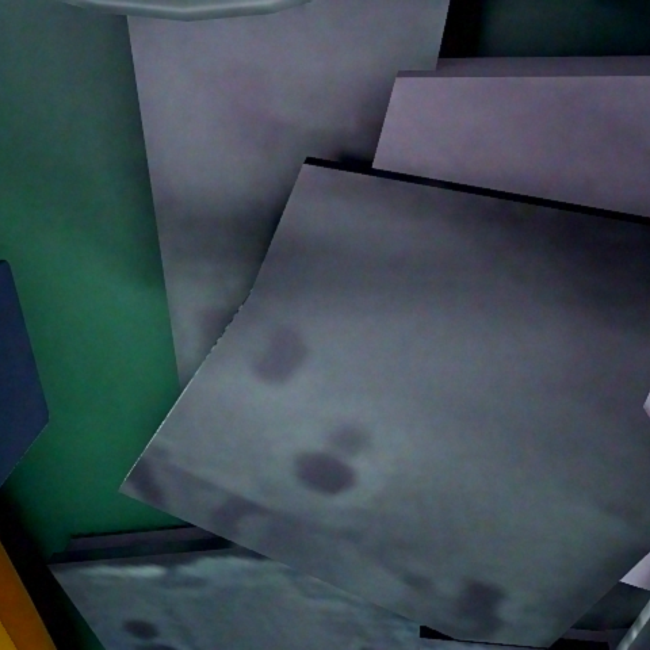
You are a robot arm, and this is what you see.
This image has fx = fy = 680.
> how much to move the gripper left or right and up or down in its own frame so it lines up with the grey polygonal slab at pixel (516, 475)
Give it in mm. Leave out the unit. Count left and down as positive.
(-24, 30)
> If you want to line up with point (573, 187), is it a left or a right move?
right
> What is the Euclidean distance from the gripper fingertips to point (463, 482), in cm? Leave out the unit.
3.8
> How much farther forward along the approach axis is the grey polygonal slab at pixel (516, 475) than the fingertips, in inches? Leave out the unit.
0.5
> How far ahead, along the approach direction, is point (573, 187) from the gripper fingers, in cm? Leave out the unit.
0.9
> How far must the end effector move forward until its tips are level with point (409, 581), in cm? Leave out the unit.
1.7
